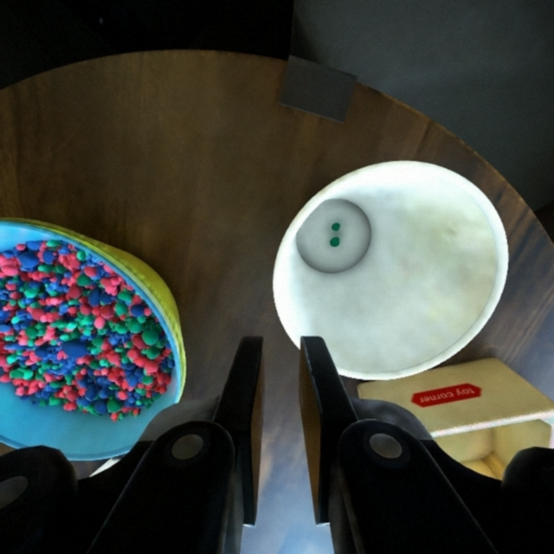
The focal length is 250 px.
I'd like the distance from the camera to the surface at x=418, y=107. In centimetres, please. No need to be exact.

71 centimetres

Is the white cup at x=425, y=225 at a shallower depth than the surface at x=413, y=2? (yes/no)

Yes

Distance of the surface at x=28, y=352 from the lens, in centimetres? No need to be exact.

19 centimetres

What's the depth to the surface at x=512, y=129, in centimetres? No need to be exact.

72 centimetres

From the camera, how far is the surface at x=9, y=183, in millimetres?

195 millimetres

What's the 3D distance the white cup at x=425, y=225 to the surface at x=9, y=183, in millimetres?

292 millimetres

